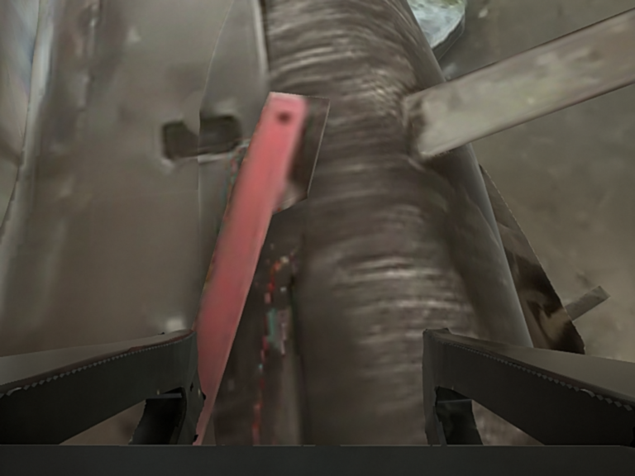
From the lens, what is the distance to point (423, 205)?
156mm

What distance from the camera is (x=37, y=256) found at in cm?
14.6

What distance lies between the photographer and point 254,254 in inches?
5.24

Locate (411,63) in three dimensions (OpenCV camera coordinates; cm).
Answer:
(3.2, -5.9, 18.6)

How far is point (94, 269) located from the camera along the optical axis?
14.4 cm

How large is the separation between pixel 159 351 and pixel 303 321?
56 millimetres

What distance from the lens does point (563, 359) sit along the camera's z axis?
0.064 meters

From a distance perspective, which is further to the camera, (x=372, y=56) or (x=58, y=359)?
(x=372, y=56)

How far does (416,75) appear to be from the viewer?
18.5 cm

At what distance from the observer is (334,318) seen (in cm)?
13.7

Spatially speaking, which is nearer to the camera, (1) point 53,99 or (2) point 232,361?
(2) point 232,361

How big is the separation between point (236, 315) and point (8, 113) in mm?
81

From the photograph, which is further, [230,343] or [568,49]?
[568,49]

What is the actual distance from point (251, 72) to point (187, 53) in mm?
23

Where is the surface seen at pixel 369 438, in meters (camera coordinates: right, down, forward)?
(0.012, 0.046, 0.125)

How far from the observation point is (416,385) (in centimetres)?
13.2
